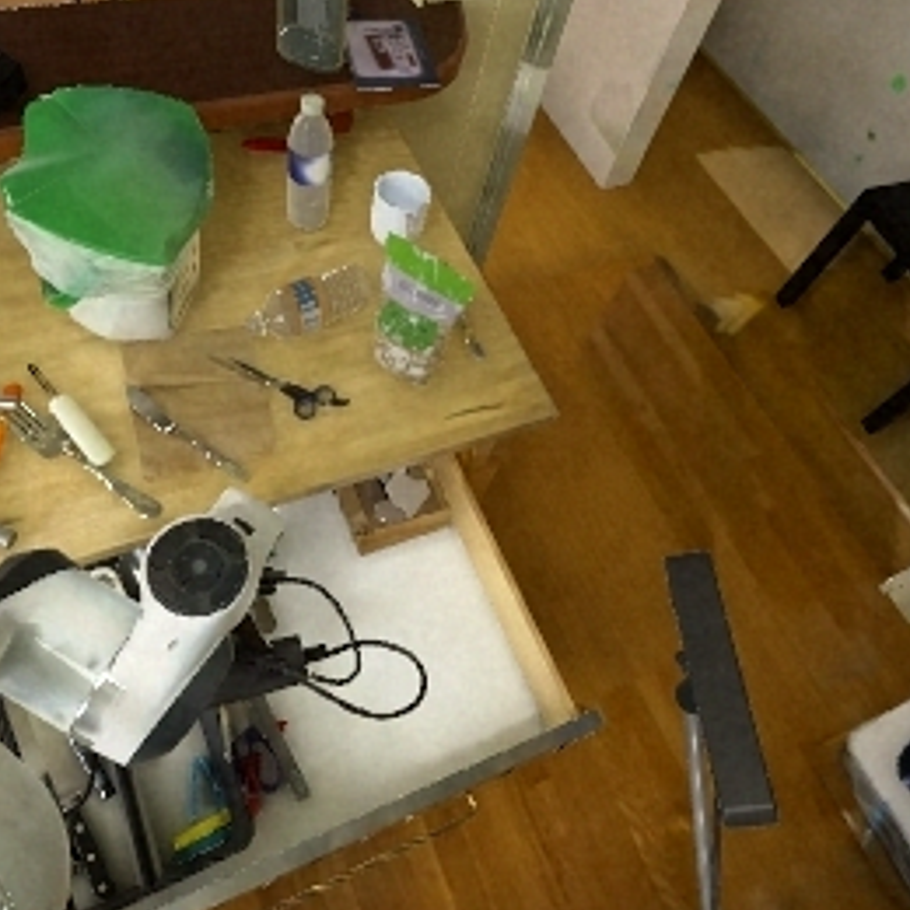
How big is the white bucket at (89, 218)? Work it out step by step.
Physical size ≈ 31.0 cm
Edges: (105, 88), (105, 339)
Size in pixels = 339 - 88 = 251 px
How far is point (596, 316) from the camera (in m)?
2.404
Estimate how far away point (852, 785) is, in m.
1.679
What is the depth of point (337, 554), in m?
1.135
